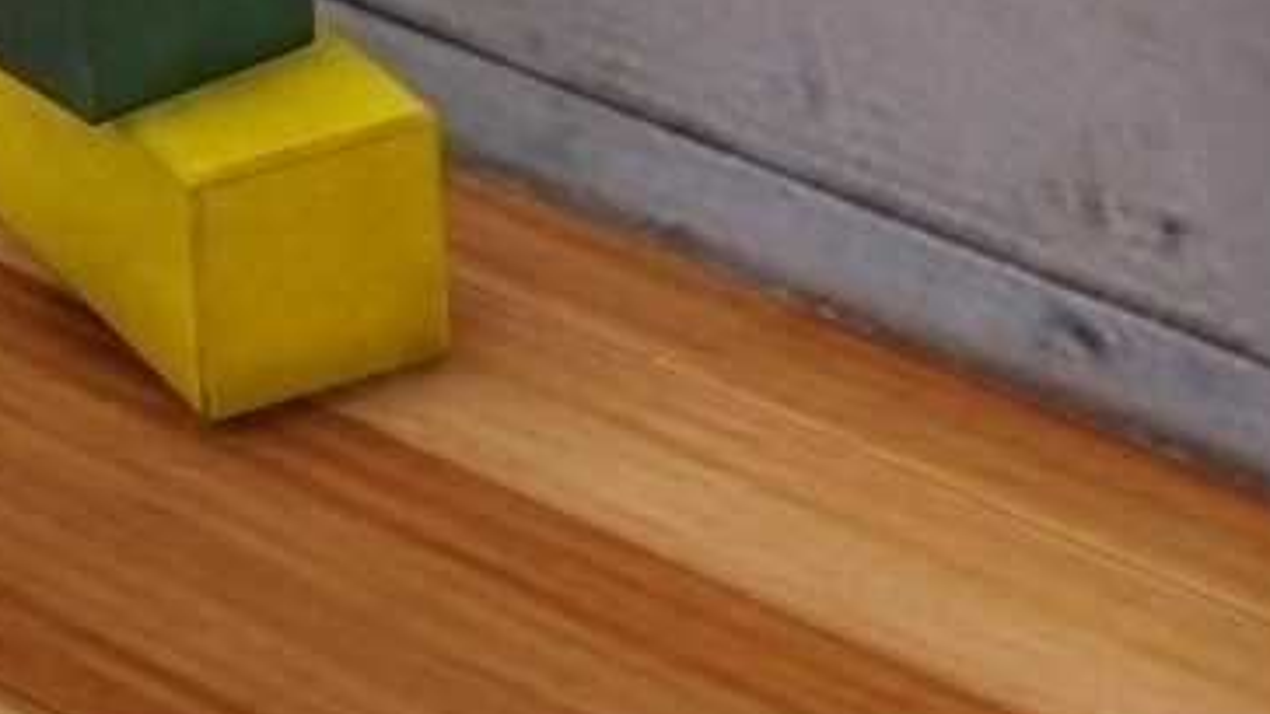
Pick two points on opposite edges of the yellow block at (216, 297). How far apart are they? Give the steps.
True size ≈ 3.4 cm
Opposite edges: (198, 87), (227, 416)
Size in the image = √((227 − 198)² + (416 − 87)²) = 330 px
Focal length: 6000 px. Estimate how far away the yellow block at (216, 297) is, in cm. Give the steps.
Depth = focal length × true size ÷ size in the image = 6000 × 3.4 ÷ 330 = 61.8 cm
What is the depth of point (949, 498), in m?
0.599
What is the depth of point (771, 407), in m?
0.616
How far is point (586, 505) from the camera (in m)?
0.600
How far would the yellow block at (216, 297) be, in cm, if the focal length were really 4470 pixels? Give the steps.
Depth = focal length × true size ÷ size in the image = 4470 × 3.4 ÷ 330 = 46.1 cm
